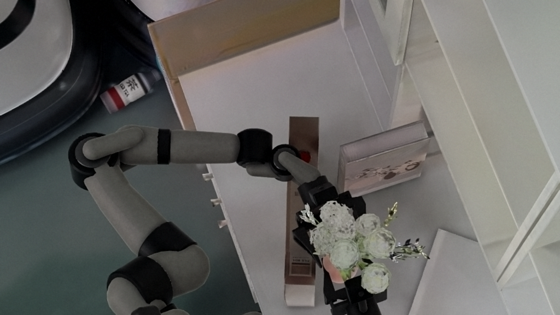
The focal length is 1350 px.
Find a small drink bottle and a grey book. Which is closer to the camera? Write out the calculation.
Small drink bottle: at (128, 91), depth ~ 357.8 cm
Grey book: at (408, 155), depth ~ 257.0 cm
Compare the depths: 257.0 < 357.8
Closer to the camera: grey book
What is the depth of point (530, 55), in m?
1.609
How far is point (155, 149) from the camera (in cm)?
237.9
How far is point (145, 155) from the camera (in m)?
2.381
